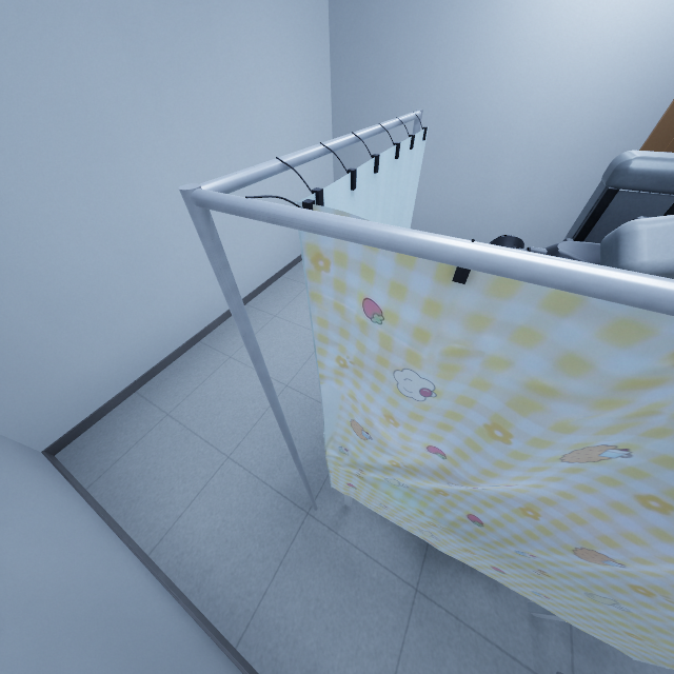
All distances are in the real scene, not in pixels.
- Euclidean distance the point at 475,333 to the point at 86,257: 201.2 centimetres.
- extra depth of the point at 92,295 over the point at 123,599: 65.7 centimetres.
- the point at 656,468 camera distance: 32.0 centimetres.
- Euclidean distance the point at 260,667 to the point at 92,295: 202.2 centimetres.
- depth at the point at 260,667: 102.6 centimetres.
